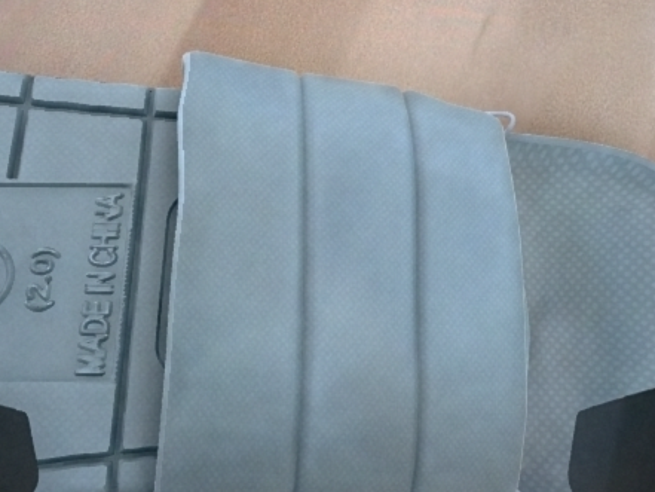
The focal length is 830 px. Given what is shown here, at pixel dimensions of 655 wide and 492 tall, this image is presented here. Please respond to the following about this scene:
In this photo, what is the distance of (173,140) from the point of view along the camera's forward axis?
176 mm

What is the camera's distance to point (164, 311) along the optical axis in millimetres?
165

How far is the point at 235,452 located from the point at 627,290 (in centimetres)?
11.3

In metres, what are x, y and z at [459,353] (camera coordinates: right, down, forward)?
(0.026, 0.021, 0.166)

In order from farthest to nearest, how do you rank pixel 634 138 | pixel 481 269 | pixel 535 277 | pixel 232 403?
1. pixel 634 138
2. pixel 535 277
3. pixel 481 269
4. pixel 232 403

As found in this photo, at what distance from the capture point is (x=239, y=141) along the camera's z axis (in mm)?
166

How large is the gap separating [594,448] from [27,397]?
104mm

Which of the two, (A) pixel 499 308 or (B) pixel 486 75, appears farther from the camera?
(B) pixel 486 75

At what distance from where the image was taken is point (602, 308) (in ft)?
0.689

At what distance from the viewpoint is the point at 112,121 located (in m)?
0.175

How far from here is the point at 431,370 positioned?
163 mm

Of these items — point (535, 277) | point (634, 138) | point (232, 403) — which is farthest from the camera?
point (634, 138)

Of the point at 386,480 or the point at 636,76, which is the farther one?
the point at 636,76

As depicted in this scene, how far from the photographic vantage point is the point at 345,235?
0.165m

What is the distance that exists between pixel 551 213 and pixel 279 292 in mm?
93

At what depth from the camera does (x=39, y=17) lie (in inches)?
9.75

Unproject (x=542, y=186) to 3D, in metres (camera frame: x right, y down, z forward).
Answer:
(0.058, -0.016, 0.221)

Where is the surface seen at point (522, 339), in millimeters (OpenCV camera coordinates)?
(40, 19, 171)

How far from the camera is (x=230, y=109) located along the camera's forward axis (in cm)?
16.8

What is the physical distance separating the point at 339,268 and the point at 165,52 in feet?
0.377

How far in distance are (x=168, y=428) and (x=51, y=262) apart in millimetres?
43

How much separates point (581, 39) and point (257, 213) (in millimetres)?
142

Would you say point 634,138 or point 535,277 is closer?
point 535,277
